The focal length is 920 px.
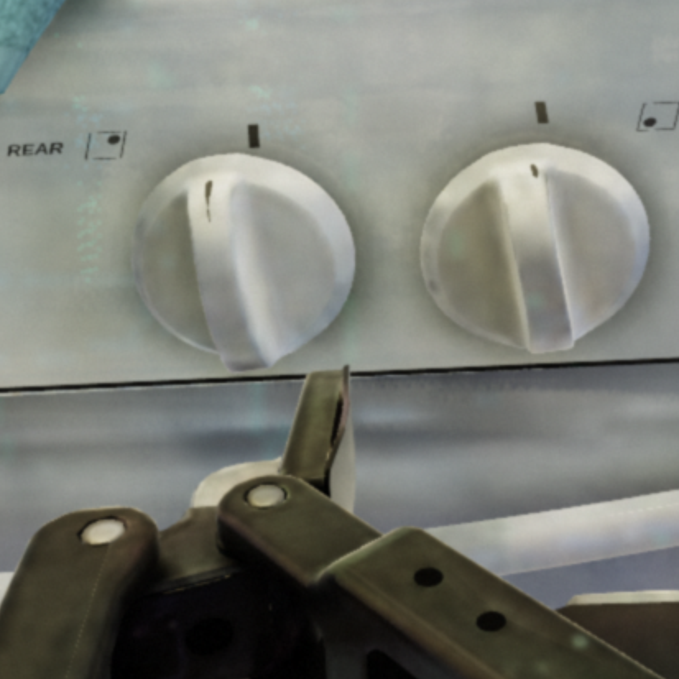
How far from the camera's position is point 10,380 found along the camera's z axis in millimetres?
273

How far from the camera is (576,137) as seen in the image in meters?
0.230

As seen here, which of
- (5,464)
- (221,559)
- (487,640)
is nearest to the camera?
(487,640)

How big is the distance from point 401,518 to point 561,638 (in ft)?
0.734

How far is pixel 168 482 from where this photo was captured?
0.997 feet

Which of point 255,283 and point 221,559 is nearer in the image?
point 221,559

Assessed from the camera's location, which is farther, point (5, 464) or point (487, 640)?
point (5, 464)

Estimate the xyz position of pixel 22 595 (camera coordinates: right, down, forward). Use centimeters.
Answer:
(-3.2, 2.6, 10.2)

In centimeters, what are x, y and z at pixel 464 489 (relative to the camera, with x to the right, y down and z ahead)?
(4.0, 4.7, 29.4)

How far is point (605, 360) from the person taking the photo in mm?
244

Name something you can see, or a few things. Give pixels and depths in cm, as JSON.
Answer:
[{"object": "stove knob", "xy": [520, 214], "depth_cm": 21.0}]

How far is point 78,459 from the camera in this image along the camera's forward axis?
0.302 m

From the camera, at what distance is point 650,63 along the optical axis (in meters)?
0.221

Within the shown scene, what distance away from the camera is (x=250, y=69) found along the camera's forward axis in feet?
0.767

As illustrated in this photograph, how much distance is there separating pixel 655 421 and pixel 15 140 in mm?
197

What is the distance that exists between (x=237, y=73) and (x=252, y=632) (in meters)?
0.158

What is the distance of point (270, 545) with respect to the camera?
106 millimetres
